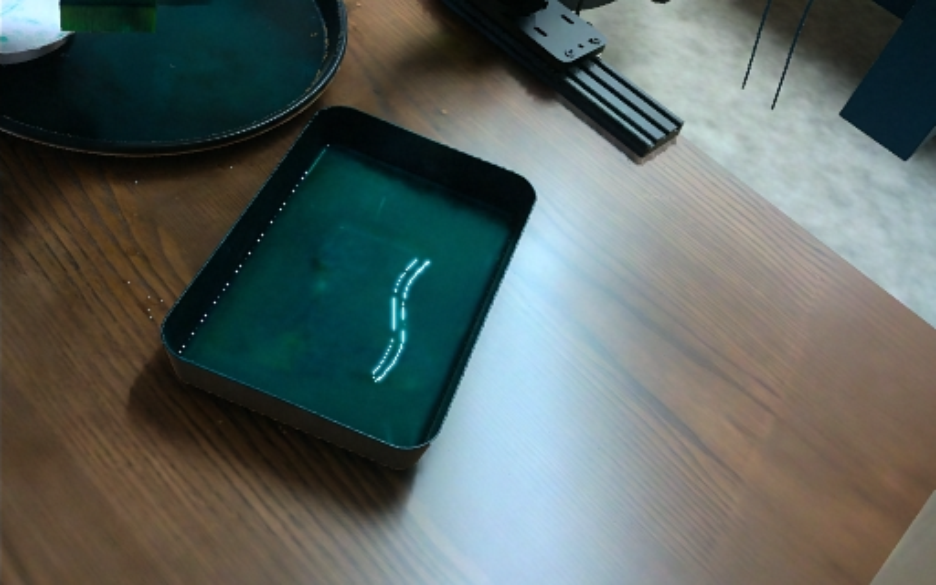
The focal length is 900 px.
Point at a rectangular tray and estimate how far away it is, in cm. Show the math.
Location: (379, 251)
Edge pixels: (230, 227), (480, 331)
Size in pixels = √((480 − 230)² + (331 − 227)²) = 271 px
Physical size ≈ 18.9 cm
Depth = focal length × physical size ÷ size in pixels = 900 × 18.9 ÷ 271 = 62.8 cm
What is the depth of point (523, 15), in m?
0.85
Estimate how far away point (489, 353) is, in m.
0.65
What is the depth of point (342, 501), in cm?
55.5
